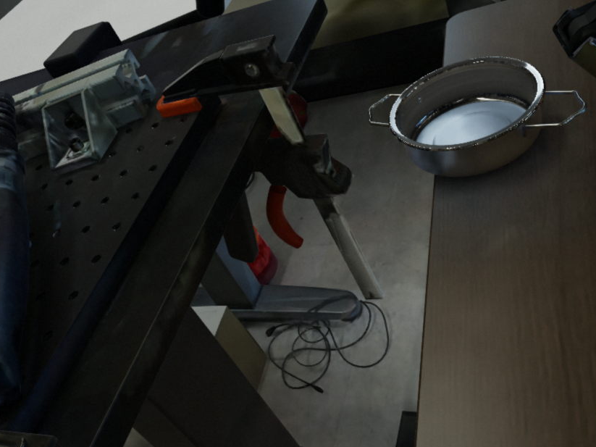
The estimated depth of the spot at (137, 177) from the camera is 15 inches.
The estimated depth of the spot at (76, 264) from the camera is 13 inches.
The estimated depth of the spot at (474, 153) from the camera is 15 inches.
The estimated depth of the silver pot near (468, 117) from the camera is 17 inches.
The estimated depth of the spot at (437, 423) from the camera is 11 inches.
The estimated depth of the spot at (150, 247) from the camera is 13 inches.
